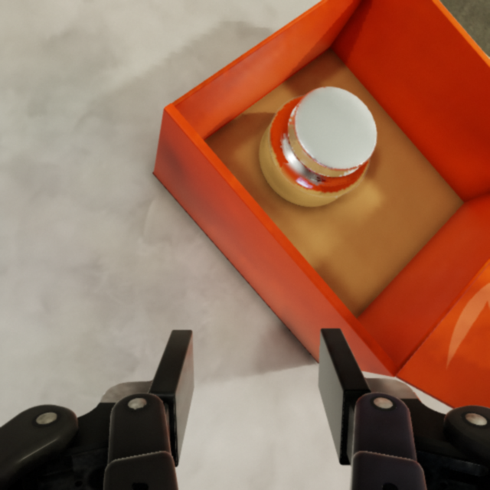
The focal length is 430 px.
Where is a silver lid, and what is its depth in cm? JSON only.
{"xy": [344, 137], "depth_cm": 29.6}
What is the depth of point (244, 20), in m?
0.373
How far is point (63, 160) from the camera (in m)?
0.311
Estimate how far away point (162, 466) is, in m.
0.073
